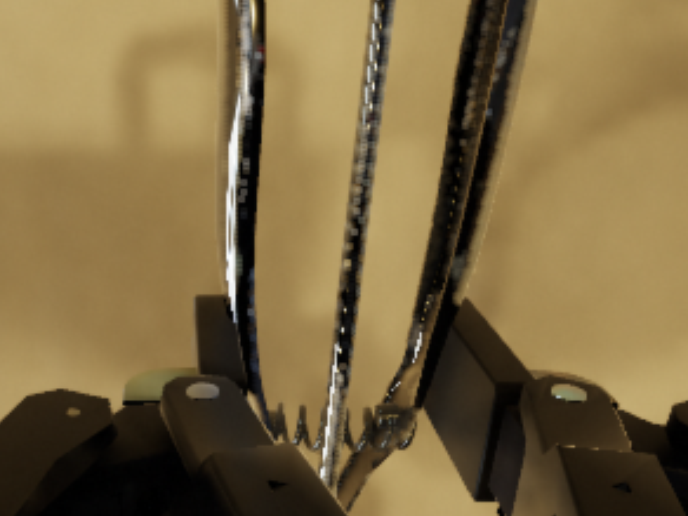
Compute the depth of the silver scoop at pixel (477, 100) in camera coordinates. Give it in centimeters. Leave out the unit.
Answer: 15.6
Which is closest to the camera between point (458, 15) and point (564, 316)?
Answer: point (458, 15)
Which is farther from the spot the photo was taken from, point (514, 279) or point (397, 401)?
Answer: point (514, 279)
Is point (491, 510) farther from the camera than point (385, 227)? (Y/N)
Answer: Y.
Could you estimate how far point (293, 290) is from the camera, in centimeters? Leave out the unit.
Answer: 26.6
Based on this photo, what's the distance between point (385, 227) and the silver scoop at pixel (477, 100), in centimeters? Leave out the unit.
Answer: 10.9
